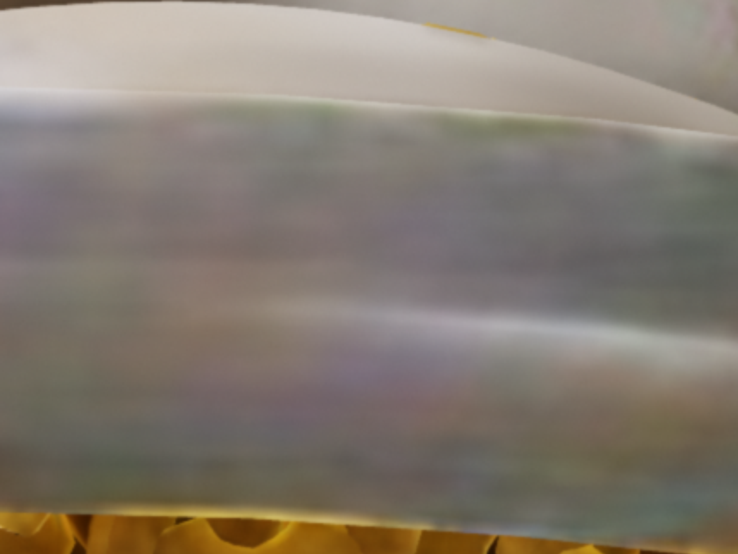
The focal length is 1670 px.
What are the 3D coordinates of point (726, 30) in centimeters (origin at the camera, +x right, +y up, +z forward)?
(2.9, 2.0, 14.1)

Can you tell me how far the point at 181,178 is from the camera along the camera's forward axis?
0.026 m

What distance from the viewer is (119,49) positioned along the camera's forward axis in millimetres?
70

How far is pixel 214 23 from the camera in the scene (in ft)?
0.264

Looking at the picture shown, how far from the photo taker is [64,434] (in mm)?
27

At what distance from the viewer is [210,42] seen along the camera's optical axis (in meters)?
0.073

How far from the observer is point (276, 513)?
29mm

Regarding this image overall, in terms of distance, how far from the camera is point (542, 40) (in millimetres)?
141

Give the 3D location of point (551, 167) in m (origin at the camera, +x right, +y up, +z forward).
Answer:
(0.003, 0.002, 0.027)

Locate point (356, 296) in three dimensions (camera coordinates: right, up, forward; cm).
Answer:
(0.0, 0.0, 2.6)

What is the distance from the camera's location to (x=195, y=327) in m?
0.026

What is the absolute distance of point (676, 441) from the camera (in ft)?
0.090
